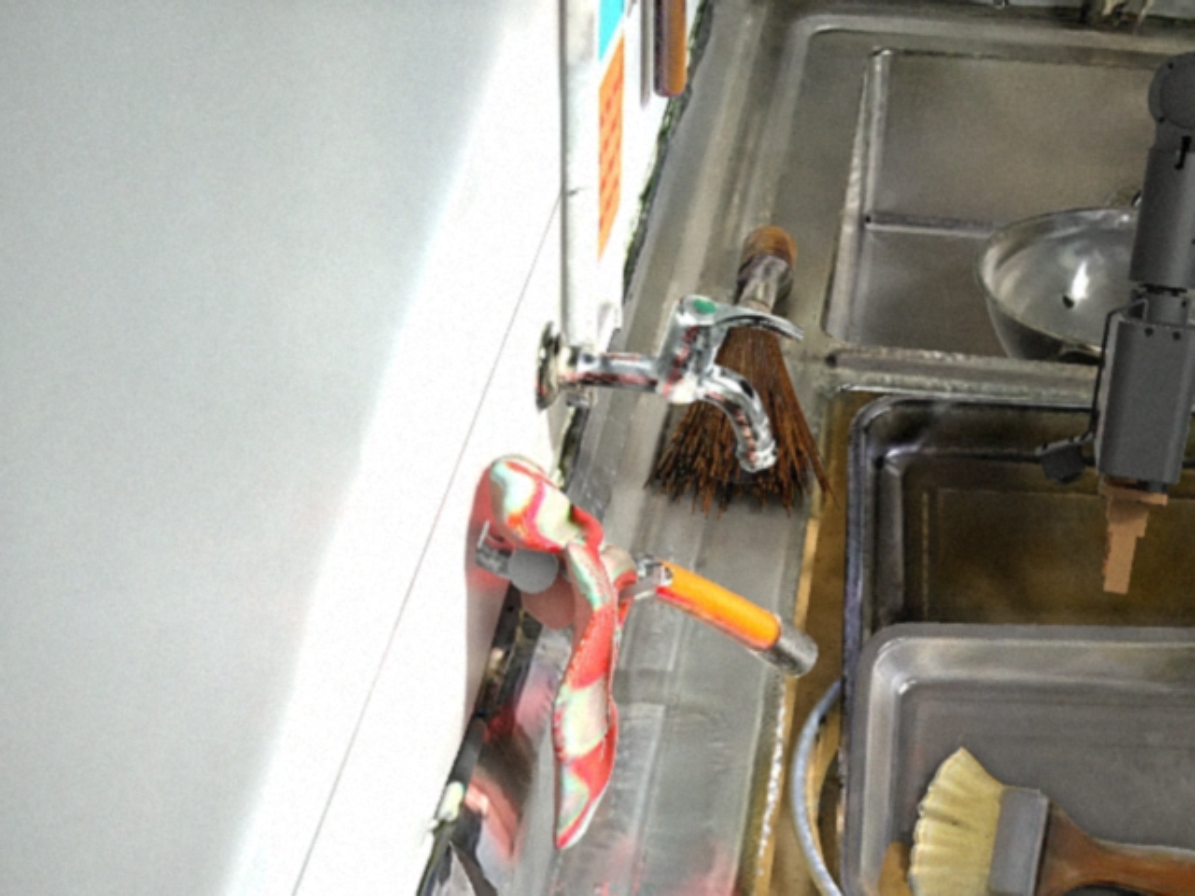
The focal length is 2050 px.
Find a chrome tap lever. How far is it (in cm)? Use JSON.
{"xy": [710, 325], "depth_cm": 101.2}
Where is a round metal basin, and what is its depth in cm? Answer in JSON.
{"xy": [824, 725], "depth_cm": 125.9}
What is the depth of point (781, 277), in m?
1.47
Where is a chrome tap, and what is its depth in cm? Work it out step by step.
Location: (699, 374)
Opposite edges: (537, 349), (767, 416)
Size in the image = sqrt((767 - 537)**2 + (416 - 349)**2) = 240 px
Real size ~ 12.2 cm
Distance from the camera = focal length * real size / size in the image = 2050 * 12.2 / 240 = 104.2 cm
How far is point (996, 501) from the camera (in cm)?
137.3
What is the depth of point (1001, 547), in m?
1.35
